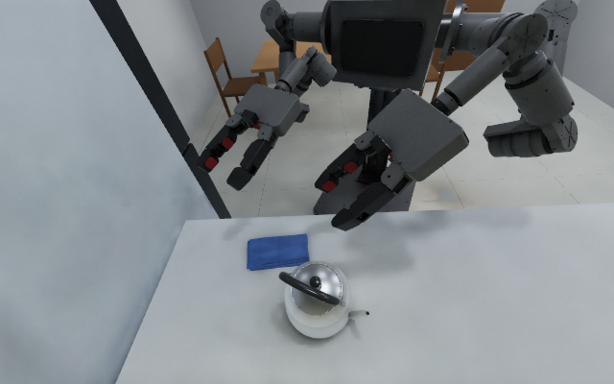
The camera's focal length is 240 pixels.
[request] Give the 3D distance separating the blue cloth at pixel [259, 256] and the silver kettle at pixel [320, 321].
[reply] 0.262 m
[request] Which sits further from the lens, the silver kettle at pixel [320, 321] or the blue cloth at pixel [259, 256]?
[reply] The blue cloth
[request] Depth estimate for pixel [31, 93], please.
[reply] 0.404 m
